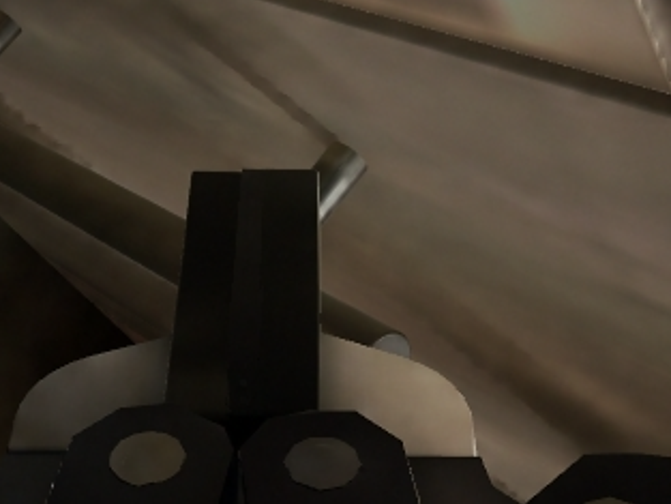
**Question:** Find the difference in distance from the camera, the point at (654, 71) versus the point at (339, 384). In millimeters, please.
**Answer:** That's about 40 mm.

**Question:** In terms of depth, which comes first from the camera: the point at (296, 481) or the point at (489, 449)?
**Answer:** The nearer one is the point at (296, 481).

**Question:** how far apart the point at (612, 468) and the point at (314, 260)
In millimeters, please.
**Answer:** roughly 34 mm

**Question:** How much farther off is the point at (258, 155) than the point at (612, 468)? In millimeters, please.
**Answer:** Close to 190 mm.

